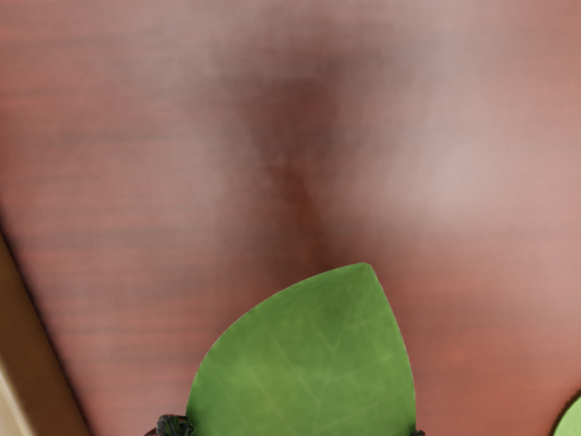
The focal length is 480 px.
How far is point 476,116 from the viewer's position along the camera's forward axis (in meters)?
0.13

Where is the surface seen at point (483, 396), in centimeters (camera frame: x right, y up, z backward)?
(6.2, -5.8, -15.0)

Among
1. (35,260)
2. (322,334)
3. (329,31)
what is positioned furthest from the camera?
(35,260)

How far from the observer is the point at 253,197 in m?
0.14

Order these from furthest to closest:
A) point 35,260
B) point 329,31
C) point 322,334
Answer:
point 35,260 → point 329,31 → point 322,334

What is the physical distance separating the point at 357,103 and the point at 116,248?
0.269ft

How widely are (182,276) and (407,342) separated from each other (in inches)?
2.84

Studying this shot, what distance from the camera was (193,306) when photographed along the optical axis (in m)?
0.15

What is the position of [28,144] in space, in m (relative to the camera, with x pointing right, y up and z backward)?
(-0.073, 0.020, -0.140)

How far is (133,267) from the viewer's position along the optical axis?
0.481 feet

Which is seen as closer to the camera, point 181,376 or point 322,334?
point 322,334

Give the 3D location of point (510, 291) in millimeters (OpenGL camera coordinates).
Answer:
(67, -22, -141)

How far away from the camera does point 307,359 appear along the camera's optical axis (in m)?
0.09

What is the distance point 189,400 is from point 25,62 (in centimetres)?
10.2

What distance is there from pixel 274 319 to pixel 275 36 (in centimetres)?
8.0

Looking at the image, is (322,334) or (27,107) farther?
(27,107)

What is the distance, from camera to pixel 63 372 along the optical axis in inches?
6.15

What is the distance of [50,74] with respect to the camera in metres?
0.14

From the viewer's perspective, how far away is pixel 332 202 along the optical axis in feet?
0.45

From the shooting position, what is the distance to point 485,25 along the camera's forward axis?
0.12 metres

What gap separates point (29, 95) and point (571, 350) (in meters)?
0.18

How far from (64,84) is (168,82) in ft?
0.09
